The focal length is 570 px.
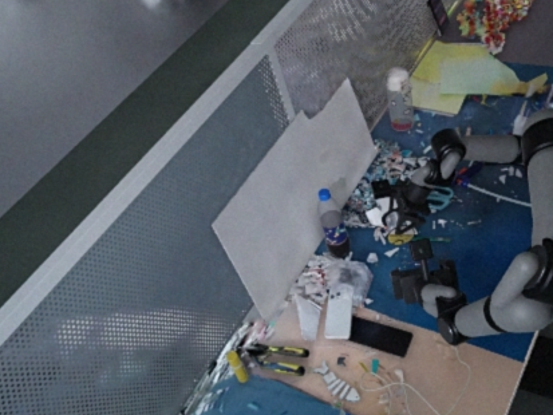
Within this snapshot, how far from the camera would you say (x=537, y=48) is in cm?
192.8

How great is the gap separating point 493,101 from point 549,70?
8.59 inches

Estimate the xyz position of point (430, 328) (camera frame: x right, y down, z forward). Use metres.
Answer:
(0.362, 0.286, 1.328)

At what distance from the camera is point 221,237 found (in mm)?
1291

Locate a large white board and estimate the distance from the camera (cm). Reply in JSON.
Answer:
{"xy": [275, 220], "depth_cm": 143.1}

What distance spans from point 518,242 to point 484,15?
1094 millimetres

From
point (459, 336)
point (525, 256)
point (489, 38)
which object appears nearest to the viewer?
point (525, 256)

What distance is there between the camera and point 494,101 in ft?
5.930

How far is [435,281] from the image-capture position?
114.7 centimetres

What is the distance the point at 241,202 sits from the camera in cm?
133.1

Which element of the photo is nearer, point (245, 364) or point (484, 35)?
point (245, 364)

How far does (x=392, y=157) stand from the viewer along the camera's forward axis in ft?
5.680

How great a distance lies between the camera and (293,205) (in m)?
1.484

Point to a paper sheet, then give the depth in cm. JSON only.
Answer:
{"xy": [517, 90], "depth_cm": 180.7}

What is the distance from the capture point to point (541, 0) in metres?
2.112

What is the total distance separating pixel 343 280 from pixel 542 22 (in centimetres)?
126.7

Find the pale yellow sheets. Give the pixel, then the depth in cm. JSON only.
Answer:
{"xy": [421, 94], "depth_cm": 191.9}

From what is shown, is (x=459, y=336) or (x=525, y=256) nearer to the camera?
(x=525, y=256)

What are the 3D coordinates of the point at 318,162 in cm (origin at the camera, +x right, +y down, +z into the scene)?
(11.3, -12.1, 154.6)

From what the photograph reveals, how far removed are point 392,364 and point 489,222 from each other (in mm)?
476
